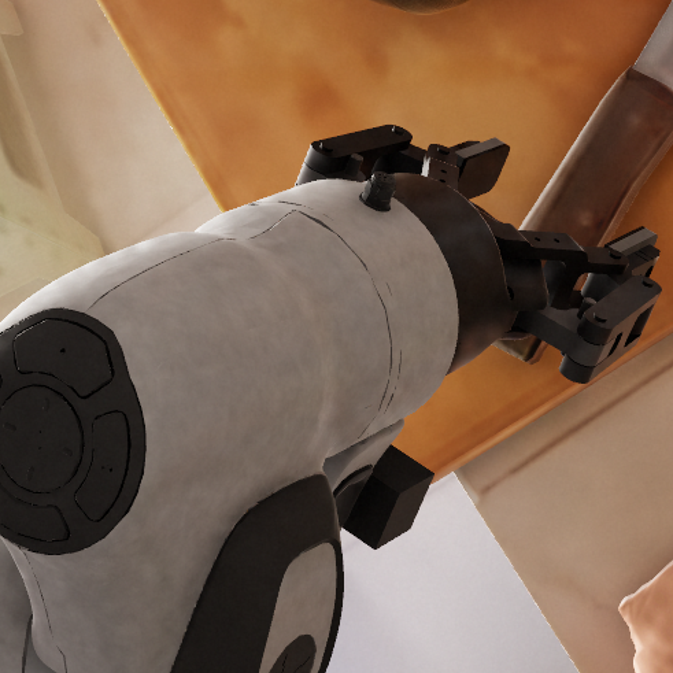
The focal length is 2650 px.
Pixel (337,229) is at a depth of 33.8 in.
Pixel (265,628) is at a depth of 32.1 in.
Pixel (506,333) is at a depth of 37.4 in.
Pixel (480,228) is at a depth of 36.5 in.
